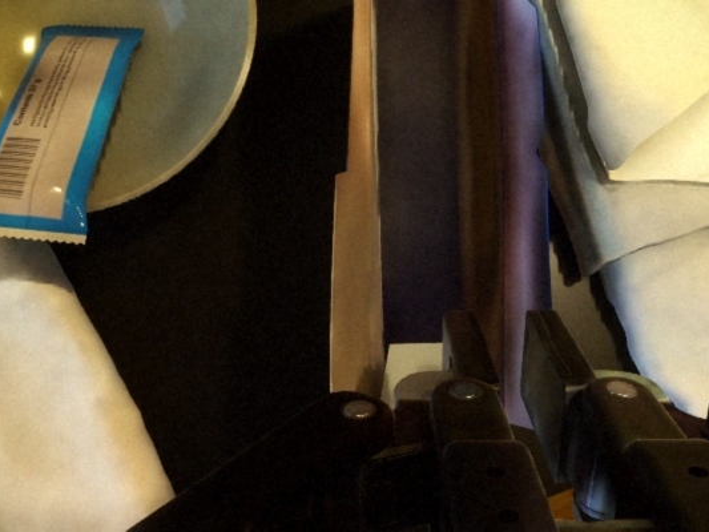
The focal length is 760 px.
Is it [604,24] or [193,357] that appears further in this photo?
[193,357]

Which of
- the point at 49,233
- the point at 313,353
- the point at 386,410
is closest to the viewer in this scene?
the point at 386,410

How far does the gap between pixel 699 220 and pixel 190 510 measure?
0.30 metres

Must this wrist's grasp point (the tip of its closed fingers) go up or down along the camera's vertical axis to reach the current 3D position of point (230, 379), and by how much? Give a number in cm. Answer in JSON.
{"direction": "down", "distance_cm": 3.6}

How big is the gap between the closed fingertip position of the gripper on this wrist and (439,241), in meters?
0.20

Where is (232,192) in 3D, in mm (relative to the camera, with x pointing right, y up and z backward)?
(-60, 36, -374)

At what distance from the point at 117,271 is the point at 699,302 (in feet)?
0.90

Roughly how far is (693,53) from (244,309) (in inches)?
9.32

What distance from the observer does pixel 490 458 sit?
102 mm

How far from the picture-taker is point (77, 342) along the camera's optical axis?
352mm

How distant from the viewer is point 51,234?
294 mm

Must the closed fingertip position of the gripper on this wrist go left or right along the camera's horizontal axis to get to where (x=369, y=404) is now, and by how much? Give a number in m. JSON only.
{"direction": "left", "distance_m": 0.030}

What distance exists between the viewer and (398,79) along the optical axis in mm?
376

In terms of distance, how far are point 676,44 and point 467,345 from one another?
0.812ft

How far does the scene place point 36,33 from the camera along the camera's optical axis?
37.3 centimetres

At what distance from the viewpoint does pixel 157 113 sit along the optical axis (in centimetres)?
36.6

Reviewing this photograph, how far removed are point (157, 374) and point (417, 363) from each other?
18.2 cm

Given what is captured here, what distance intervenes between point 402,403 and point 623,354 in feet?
0.86

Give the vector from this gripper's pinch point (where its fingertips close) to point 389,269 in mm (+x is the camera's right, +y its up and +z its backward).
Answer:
(-16, 17, -195)

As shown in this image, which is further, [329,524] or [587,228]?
[587,228]

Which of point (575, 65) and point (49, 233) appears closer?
point (49, 233)

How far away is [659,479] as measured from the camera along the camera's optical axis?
98mm

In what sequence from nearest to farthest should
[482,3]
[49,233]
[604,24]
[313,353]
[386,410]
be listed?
[386,410]
[482,3]
[49,233]
[604,24]
[313,353]

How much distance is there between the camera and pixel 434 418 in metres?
0.12

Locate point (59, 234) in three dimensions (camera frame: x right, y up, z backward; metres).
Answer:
(-0.113, 0.012, -0.295)

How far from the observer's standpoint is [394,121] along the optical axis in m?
0.38

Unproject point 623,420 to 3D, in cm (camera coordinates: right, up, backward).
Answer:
(4.3, -2.5, -12.0)
